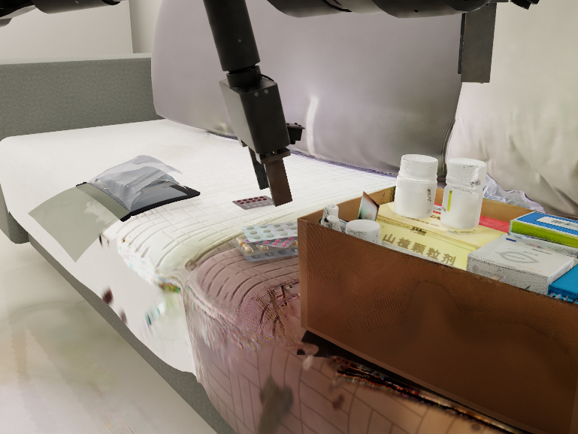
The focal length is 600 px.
Query: Camera distance of the cardboard medicine box seen at column 498, row 333?
Result: 42.8 cm
Query: is the camera less than 20 cm away from pixel column 473, row 247
Result: no
Query: Estimate the camera's range to pixel column 453, row 362.
Result: 46.2 cm
Query: Can you tell how far pixel column 561, row 337 is from the camera?
Result: 40.0 cm
